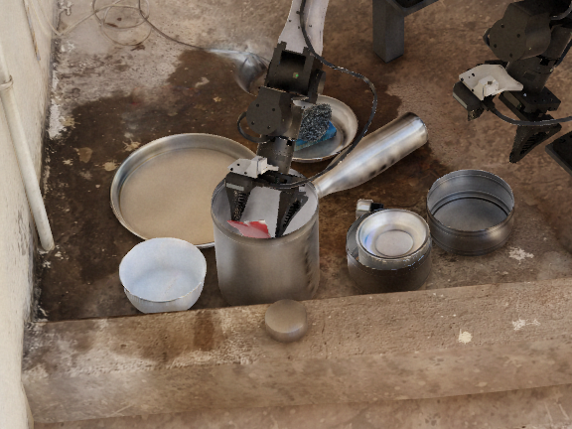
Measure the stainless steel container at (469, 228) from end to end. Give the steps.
Real span ≈ 14.3 cm
Opposite edges: (427, 213), (514, 213)
Span in the image = 514 − 427 = 87 px
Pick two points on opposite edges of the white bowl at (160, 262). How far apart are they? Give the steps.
Real span ≈ 14.3 cm
Opposite edges: (118, 275), (205, 275)
Span in the image = 205 − 118 = 87 px
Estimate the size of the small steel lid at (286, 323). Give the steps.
Real span ≈ 7.0 cm
Opposite edges: (286, 299), (286, 343)
Span in the image = 343 − 299 = 44 px
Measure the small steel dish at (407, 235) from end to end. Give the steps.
Real span ≈ 12.0 cm
Opposite edges: (357, 244), (428, 226)
Span in the image = √((428 − 357)² + (244 − 226)²) = 73 px
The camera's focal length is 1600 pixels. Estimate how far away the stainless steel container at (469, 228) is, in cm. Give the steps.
Depth = focal length × real span ÷ span in the image = 1600 × 14.3 ÷ 87 = 263.0 cm
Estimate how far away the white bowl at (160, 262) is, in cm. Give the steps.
Depth = focal length × real span ÷ span in the image = 1600 × 14.3 ÷ 87 = 263.0 cm
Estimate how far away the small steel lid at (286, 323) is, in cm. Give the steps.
Depth = focal length × real span ÷ span in the image = 1600 × 7.0 ÷ 44 = 254.5 cm
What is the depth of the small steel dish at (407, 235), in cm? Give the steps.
Depth = focal length × real span ÷ span in the image = 1600 × 12.0 ÷ 73 = 263.0 cm
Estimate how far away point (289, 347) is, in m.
2.460
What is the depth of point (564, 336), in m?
2.435
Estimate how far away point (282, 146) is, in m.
2.496
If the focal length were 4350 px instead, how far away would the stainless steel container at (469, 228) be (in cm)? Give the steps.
Depth = focal length × real span ÷ span in the image = 4350 × 14.3 ÷ 87 = 715.0 cm
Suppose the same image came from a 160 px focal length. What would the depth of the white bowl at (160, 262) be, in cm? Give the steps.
Depth = focal length × real span ÷ span in the image = 160 × 14.3 ÷ 87 = 26.3 cm
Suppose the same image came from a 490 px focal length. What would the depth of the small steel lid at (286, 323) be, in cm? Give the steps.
Depth = focal length × real span ÷ span in the image = 490 × 7.0 ÷ 44 = 78.0 cm
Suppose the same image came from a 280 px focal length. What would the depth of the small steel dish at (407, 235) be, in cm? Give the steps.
Depth = focal length × real span ÷ span in the image = 280 × 12.0 ÷ 73 = 46.0 cm
